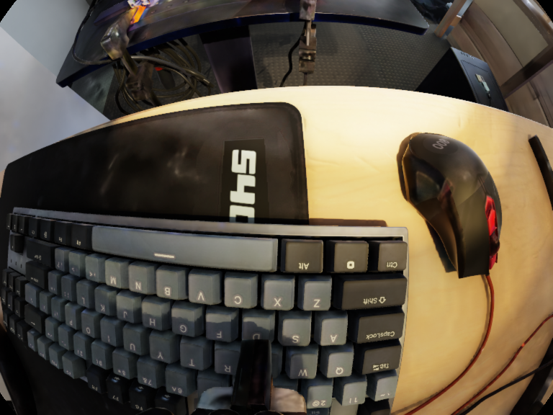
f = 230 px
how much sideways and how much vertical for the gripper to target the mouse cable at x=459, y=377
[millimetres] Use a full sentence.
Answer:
Before approaching the mouse cable at x=459, y=377, the arm must first move 169 millimeters to the right and 87 millimeters down.
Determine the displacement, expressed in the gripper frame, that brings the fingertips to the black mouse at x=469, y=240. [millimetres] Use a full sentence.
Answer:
Your fingertips get to the black mouse at x=469, y=240 if you move the hand 130 millimeters to the right, 41 millimeters up and 26 millimeters forward.
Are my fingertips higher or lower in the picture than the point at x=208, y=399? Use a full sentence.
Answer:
In the picture, the fingertips appear higher than the point at x=208, y=399.
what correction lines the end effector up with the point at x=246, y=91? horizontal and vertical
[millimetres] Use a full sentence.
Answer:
Lining the jaws up with the point at x=246, y=91 requires a translation of 14 millimeters to the left and 138 millimeters up.
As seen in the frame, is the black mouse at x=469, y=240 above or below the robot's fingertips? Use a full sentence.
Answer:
In the frame, the black mouse at x=469, y=240 is above the robot's fingertips.
